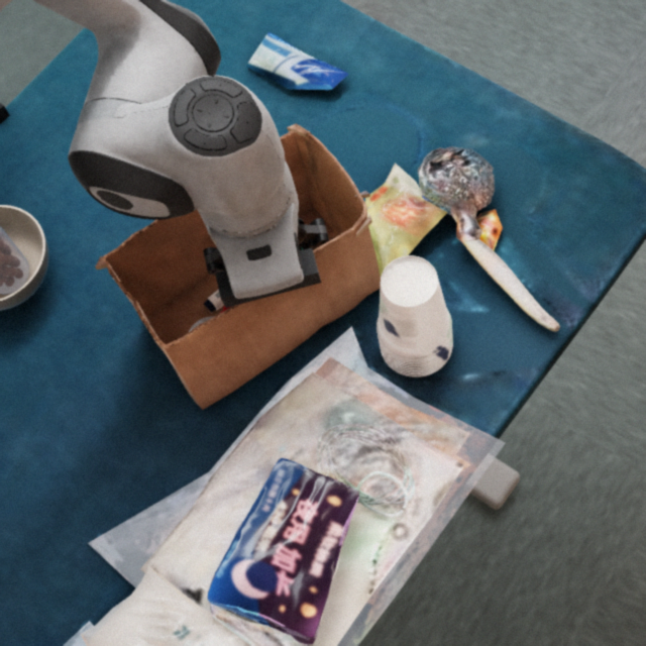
1. Where along the depth axis is the white paper cups @ (422, 316), counting from the camera?
a. 1801 mm
b. 1063 mm
b
2. What distance separates the surface at (276, 33) from the camera?
a. 830 mm
b. 1379 mm
c. 2290 mm
d. 500 mm
b
3. How far back from the lens is the long-handled utensil @ (440, 175)?
a. 3868 mm
b. 6942 mm
c. 1201 mm
d. 2155 mm
c
4. How far into the scene is the surface at (217, 265), counting from the camera?
a. 1125 mm
b. 1712 mm
c. 3965 mm
d. 2606 mm
a
5. The surface at (178, 583) is how far from the camera?
a. 1105 mm
b. 612 mm
a
6. Can you tell how far the surface at (360, 221) is from the camera?
a. 1073 mm
b. 4022 mm
c. 2078 mm
a
7. Which of the surface at (97, 158) and the surface at (431, 316) is the camera farther from?
a. the surface at (97, 158)
b. the surface at (431, 316)
b
8. Depth reading at the surface at (616, 197)?
a. 469 mm
b. 759 mm
c. 290 mm
d. 1230 mm
d
